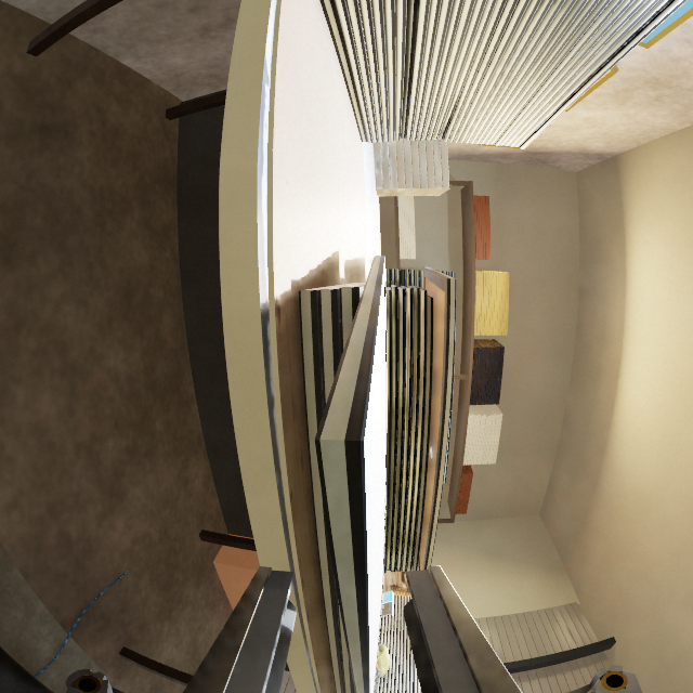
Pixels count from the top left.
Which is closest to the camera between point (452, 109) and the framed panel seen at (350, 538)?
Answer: The framed panel seen at (350, 538).
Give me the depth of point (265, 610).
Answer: Around 7.7 centimeters.
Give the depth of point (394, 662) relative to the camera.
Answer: Around 79.8 centimeters.
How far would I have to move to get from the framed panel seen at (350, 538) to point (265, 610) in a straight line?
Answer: Around 3.3 centimeters.
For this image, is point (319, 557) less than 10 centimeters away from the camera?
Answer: Nope.
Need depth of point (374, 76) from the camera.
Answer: Around 37.8 centimeters.
